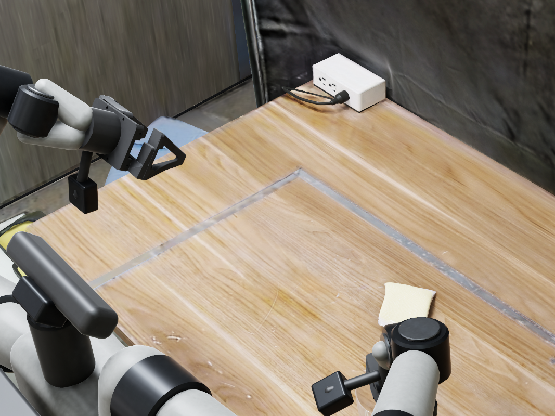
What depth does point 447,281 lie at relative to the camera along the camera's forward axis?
1.921 meters

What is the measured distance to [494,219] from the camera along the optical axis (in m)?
2.029

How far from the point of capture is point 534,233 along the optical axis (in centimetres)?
199.4

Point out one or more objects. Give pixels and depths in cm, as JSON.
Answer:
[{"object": "white power box", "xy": [355, 83], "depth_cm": 229.4}]

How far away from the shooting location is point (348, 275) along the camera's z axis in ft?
6.391

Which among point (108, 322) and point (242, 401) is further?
point (242, 401)

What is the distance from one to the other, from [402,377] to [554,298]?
70.1 centimetres

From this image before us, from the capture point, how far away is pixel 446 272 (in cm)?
193.6

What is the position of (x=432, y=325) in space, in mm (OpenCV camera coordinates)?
(170, 129, 1318)

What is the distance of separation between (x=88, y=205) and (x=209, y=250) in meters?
0.471

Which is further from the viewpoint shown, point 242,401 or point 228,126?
point 228,126

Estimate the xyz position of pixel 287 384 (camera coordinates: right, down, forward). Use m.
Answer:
(0.015, 0.261, 1.776)

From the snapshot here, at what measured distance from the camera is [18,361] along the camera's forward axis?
138.9 cm

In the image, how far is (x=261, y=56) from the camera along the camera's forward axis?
2.531 m

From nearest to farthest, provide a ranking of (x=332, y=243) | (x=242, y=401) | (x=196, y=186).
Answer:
(x=242, y=401) → (x=332, y=243) → (x=196, y=186)

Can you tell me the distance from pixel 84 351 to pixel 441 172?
0.985 metres

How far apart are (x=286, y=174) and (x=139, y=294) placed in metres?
0.382

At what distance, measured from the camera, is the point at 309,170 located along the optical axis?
2.172 meters
